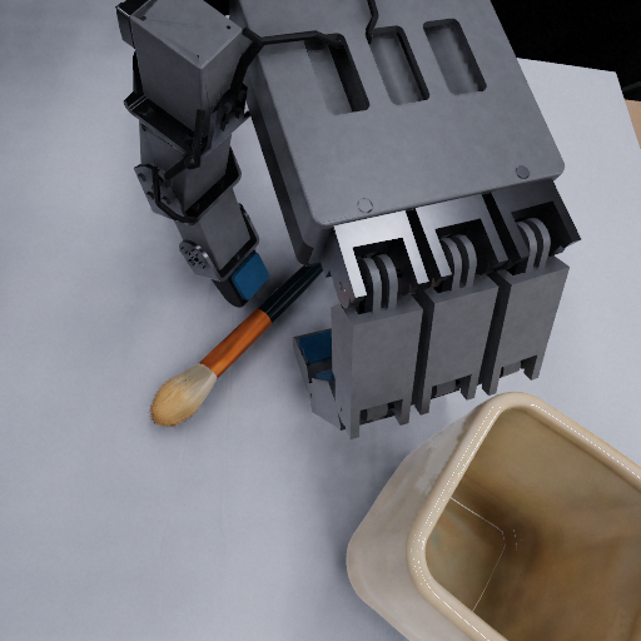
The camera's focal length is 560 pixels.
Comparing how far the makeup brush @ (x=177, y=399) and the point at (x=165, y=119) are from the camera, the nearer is the point at (x=165, y=119).
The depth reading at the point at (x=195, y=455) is 11.1 inches.
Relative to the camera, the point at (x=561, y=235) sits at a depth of 8.1 inches.
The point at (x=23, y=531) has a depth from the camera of 10.0 inches.
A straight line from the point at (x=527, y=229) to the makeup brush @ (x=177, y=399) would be 7.0 inches long.
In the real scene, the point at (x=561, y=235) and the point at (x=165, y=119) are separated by 6.3 inches, point to point.
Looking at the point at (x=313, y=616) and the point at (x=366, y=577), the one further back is the point at (x=313, y=616).
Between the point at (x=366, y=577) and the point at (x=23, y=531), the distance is 6.2 inches.
